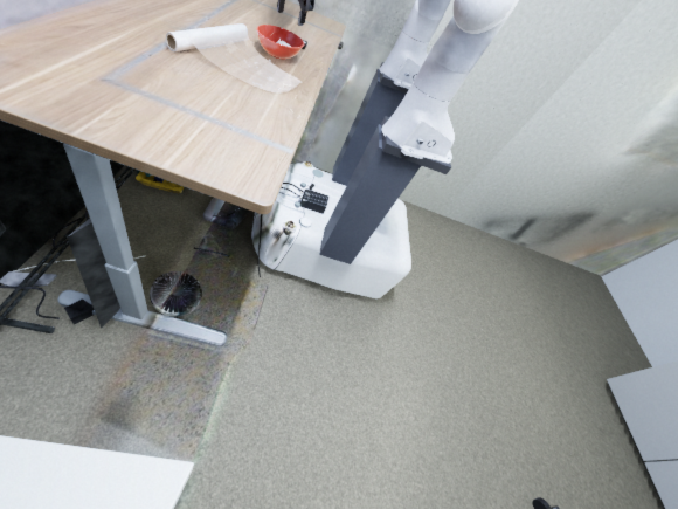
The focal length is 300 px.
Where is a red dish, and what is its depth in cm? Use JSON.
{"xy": [268, 41], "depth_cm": 96.5}
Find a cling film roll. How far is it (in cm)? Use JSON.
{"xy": [182, 43], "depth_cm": 84.4}
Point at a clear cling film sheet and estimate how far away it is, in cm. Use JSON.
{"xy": [228, 50], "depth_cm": 92.4}
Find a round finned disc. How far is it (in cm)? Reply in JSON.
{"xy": [181, 288], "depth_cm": 129.4}
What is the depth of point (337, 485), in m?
1.08
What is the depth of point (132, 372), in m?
1.11
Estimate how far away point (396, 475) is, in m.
1.15
